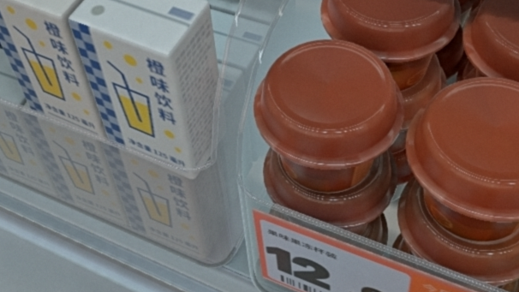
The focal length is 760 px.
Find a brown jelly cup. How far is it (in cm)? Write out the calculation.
Pixel: (318, 113)
Opposite edges: (288, 50), (370, 168)
Apparent size = √((370 − 288)² + (168 − 50)²) = 144 px
True size ≈ 5.9 cm
Distance from the camera = focal length × true size ÷ apparent size = 760 × 5.9 ÷ 144 = 31.1 cm
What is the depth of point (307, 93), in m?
0.296
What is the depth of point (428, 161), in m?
0.276
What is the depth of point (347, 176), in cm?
31.1
